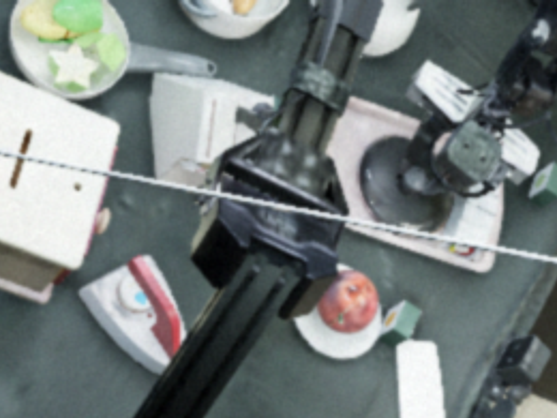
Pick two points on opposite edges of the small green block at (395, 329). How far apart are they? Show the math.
Real span: about 5.2 cm
Endpoints: (387, 346), (410, 302)
Span in pixels = sqrt((410 - 387)^2 + (346 - 302)^2) = 50 px
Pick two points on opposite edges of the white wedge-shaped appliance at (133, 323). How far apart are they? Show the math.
Real span: about 7.1 cm
Endpoints: (111, 338), (173, 297)
Span in pixels = sqrt((173 - 111)^2 + (338 - 297)^2) = 74 px
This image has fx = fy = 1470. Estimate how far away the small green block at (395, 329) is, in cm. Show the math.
Distance from the camera = focal length * real span / span in pixels = 1470 * 5.2 / 50 = 152.9 cm
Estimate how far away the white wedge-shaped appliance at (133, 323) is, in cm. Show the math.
Distance from the camera = focal length * real span / span in pixels = 1470 * 7.1 / 74 = 141.0 cm
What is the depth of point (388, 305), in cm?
152.7
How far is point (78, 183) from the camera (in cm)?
128.6
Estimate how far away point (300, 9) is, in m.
1.57
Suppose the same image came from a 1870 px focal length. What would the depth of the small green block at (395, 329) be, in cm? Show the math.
Distance from the camera = focal length * real span / span in pixels = 1870 * 5.2 / 50 = 194.5 cm
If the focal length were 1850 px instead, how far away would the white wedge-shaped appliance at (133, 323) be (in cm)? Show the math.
Distance from the camera = focal length * real span / span in pixels = 1850 * 7.1 / 74 = 177.5 cm
